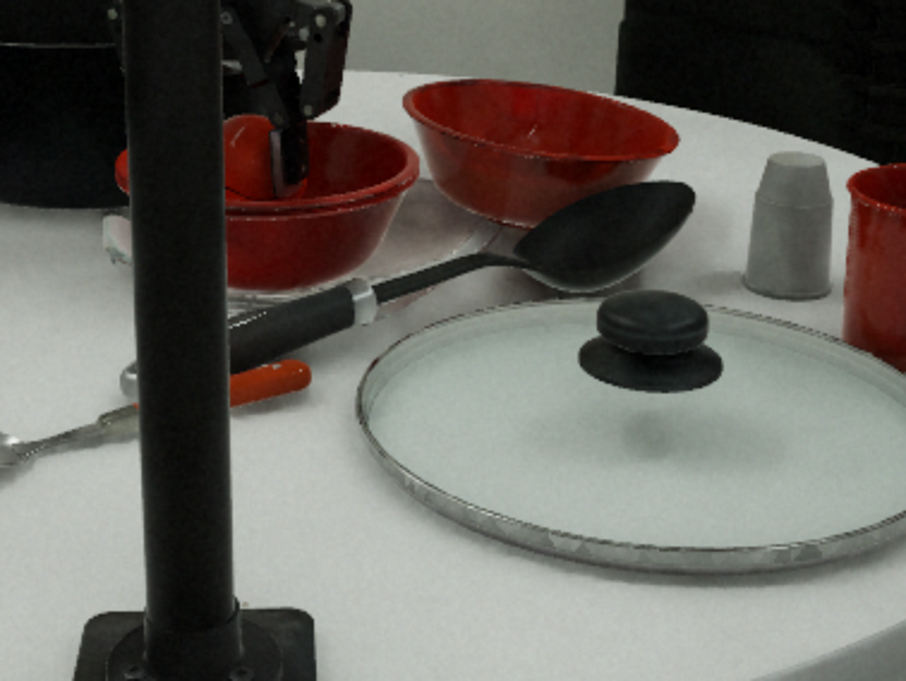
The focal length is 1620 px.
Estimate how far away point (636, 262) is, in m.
0.827
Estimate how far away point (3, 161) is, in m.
0.980
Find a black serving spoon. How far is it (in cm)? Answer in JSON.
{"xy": [598, 255], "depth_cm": 87.5}
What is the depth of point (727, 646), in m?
0.536
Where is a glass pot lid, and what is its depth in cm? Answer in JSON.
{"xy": [605, 428], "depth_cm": 63.3}
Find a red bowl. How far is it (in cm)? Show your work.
Pixel: (547, 164)
Edges: (417, 140), (651, 173)
Span in the image = √((651 - 417)² + (173 - 140)²) = 236 px
Physical span ≈ 13.4 cm
Depth = focal length · physical span / span in the image = 1620 · 13.4 / 236 = 92.0 cm
